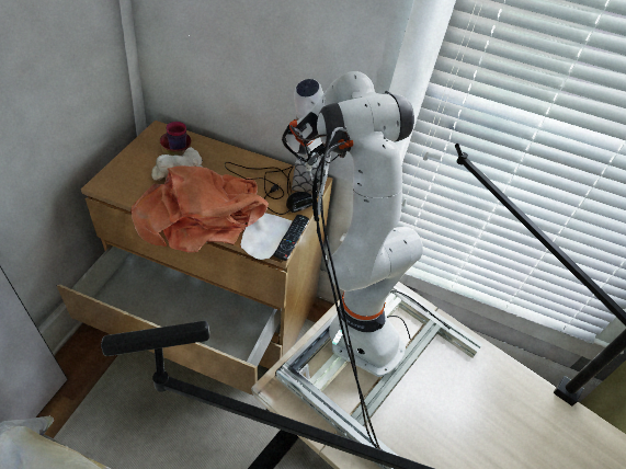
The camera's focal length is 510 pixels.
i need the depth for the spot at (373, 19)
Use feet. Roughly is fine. Roughly 5 feet from the viewpoint.
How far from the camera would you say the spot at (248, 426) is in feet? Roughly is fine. Around 7 feet.
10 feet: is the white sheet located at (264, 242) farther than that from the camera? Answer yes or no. no
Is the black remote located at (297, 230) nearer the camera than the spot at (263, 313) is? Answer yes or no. yes
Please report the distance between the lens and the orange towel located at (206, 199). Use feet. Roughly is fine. Roughly 5 feet.
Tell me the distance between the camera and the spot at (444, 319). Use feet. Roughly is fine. Looks like 5 feet.
